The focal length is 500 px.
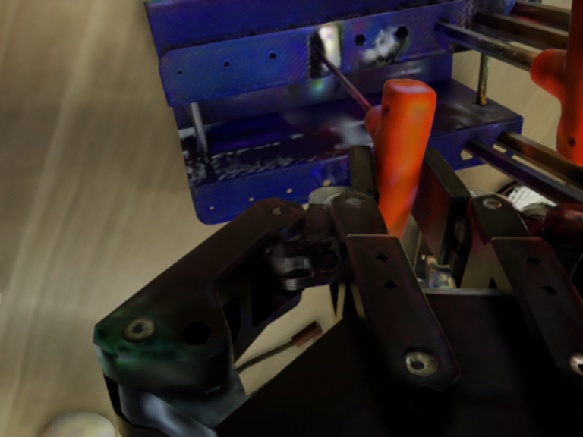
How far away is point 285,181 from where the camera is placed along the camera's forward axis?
0.880 feet

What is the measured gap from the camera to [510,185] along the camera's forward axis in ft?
1.335

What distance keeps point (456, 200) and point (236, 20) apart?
0.180 m

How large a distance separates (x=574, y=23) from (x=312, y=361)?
5.03 inches

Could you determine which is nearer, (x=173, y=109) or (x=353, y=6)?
(x=353, y=6)

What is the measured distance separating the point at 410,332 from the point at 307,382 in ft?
0.060

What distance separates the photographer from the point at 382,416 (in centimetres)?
7.5

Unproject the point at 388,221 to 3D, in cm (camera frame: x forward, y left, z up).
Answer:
(16.3, -3.1, -0.1)

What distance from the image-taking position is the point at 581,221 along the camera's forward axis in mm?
119

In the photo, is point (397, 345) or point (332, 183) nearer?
point (397, 345)

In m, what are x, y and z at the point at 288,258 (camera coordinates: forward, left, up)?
(0.123, 0.001, -0.010)

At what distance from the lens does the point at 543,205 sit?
42.1cm

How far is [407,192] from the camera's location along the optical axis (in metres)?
0.156

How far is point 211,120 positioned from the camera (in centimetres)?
32.3

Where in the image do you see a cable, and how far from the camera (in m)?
(305, 334), 0.434 m

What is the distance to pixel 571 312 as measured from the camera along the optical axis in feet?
0.280

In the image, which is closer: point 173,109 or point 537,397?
point 537,397

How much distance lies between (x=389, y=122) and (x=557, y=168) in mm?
142
